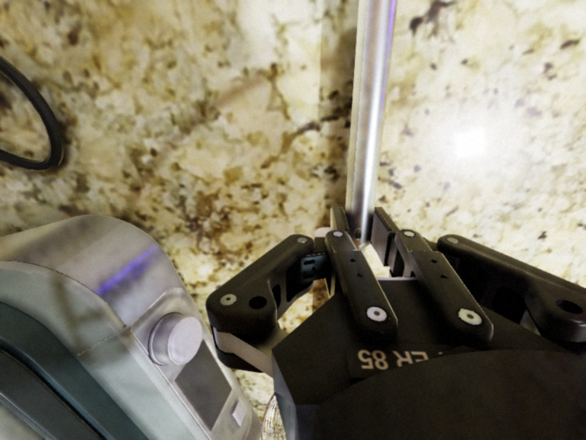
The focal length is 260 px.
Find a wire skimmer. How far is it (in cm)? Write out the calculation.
Position in the image: (367, 153)
Edges: (351, 124), (383, 128)
Apparent span = sqrt((383 - 351)**2 + (128 - 124)**2) = 32 px
Real span ~ 1.7 cm
Depth = focal length * real span / apparent span = 260 * 1.7 / 32 = 13.8 cm
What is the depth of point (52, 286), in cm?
13.3
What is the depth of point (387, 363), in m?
0.065
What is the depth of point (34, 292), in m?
0.131
